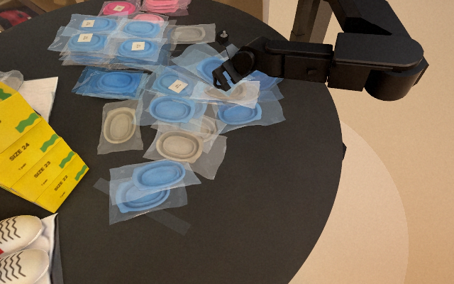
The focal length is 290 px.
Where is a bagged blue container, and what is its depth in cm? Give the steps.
Position in the image: (115, 40)
Opposite edges: (105, 41), (160, 50)
Size in the image = sqrt((160 - 105)^2 + (50 - 41)^2) = 56 px
Physical size: about 19.9 cm
Depth = focal length * physical size / size in the image = 290 * 19.9 / 56 = 103.1 cm
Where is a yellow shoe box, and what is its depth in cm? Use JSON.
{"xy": [42, 172], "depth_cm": 65.2}
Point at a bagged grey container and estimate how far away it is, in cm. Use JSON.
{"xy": [118, 123], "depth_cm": 88.4}
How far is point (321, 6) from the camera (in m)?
1.044
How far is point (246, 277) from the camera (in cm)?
64.8
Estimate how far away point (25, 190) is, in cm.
62.8
